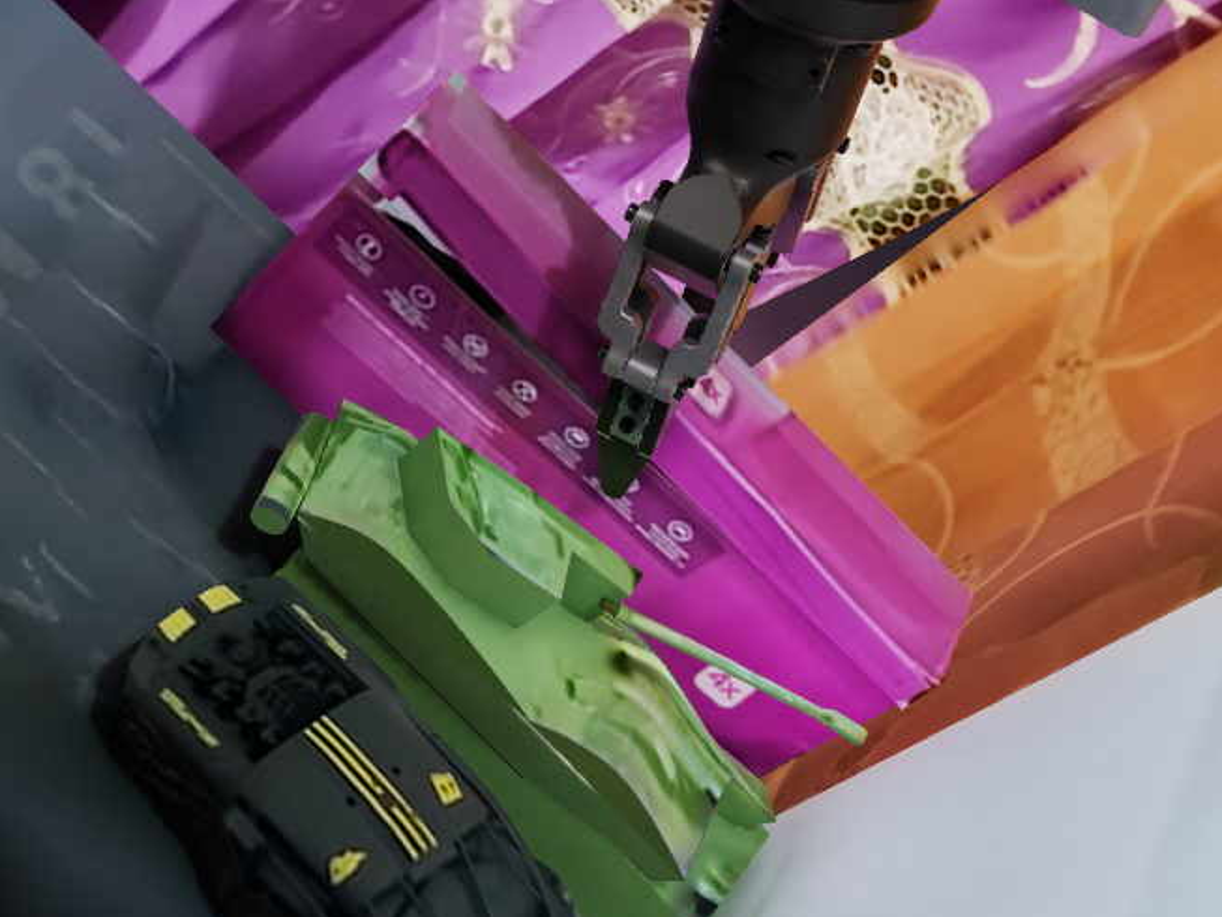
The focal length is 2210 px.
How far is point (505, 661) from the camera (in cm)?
70.3
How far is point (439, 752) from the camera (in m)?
0.68
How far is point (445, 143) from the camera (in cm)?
68.3
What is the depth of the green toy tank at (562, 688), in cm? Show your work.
Physical size ~ 21.2 cm
Endpoints: (285, 449), (755, 854)
Size in pixels = sqrt((755 - 285)**2 + (854 - 449)**2) = 620 px
Distance from the camera = focal length * physical size / size in pixels = 2210 * 21.2 / 620 = 75.6 cm
